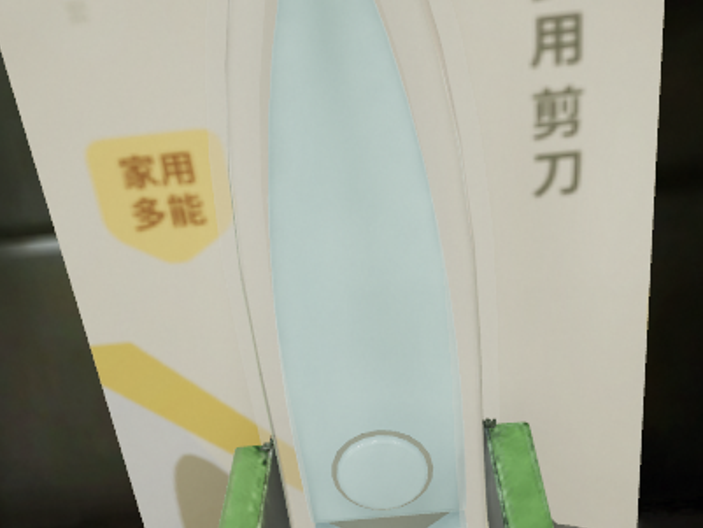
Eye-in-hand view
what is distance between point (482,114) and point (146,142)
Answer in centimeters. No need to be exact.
around 5 cm
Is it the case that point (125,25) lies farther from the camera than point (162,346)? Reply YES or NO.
NO
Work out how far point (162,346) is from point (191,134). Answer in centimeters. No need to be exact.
around 4 cm
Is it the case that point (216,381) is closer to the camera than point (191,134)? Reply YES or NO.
NO
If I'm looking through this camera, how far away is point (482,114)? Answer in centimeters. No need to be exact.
around 13 cm
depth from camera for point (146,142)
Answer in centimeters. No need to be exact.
around 13 cm
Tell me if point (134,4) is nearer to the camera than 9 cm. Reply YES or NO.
NO
